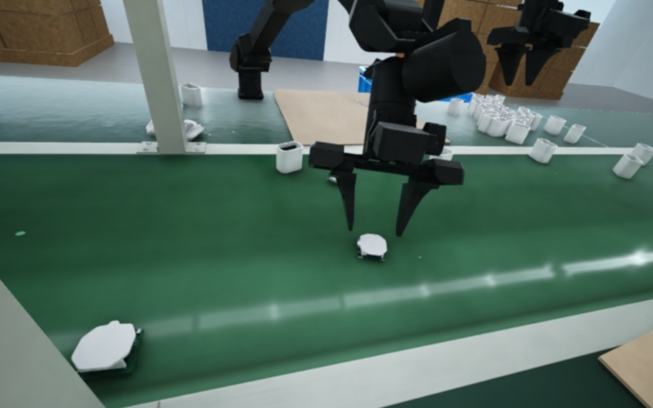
Depth of the circuit board near 369,244 from the viewer, in centimetres?
37.3 cm
depth of the white housing near 285,151
Use centimetres.
48.7 cm
If I'm looking through this camera, how far away is pixel 244,78, in centimetres?
75.0 cm
Given pixel 241,315 and pixel 13,407, return the one closer to the camera.
pixel 13,407
how much further is pixel 397,148 than pixel 182,397 from the cam
Use centimetres.
6.3 cm
